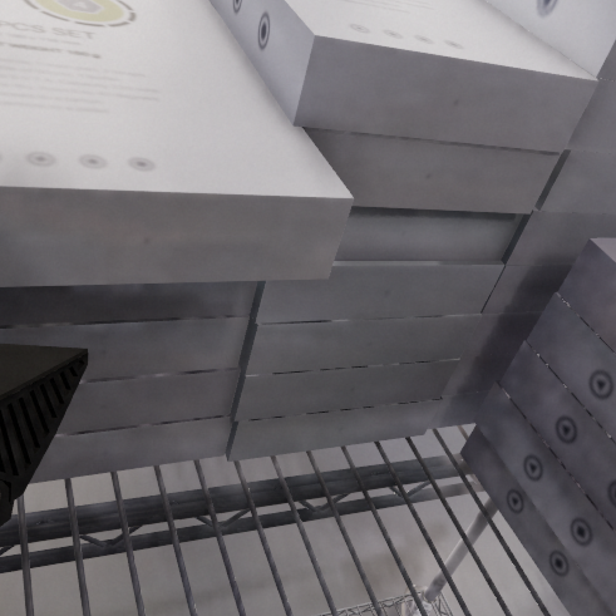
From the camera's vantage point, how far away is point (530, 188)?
27.7 cm

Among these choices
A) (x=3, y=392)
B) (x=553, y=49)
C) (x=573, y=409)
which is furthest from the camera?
(x=573, y=409)

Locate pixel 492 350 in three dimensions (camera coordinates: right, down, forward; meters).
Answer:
(0.094, 0.022, 0.350)

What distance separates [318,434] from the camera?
0.341m

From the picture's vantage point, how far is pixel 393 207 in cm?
26.0

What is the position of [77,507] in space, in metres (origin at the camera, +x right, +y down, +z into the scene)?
(-0.099, 0.086, 0.297)

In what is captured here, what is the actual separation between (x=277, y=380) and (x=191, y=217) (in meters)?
0.136

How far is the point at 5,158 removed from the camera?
0.548 feet

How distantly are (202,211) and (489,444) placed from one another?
228mm

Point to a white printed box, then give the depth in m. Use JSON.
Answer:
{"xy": [338, 34], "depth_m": 0.212}

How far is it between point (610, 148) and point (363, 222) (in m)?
0.107

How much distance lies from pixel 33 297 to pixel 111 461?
9.5cm

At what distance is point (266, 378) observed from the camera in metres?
0.301

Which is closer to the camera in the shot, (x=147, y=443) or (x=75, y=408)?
(x=75, y=408)

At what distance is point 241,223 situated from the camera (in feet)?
0.615

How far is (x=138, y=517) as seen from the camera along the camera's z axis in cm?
30.0

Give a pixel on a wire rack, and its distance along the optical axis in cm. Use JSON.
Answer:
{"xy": [232, 501], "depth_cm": 31.8}

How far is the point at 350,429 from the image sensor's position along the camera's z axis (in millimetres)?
348

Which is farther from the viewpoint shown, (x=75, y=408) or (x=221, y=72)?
(x=75, y=408)
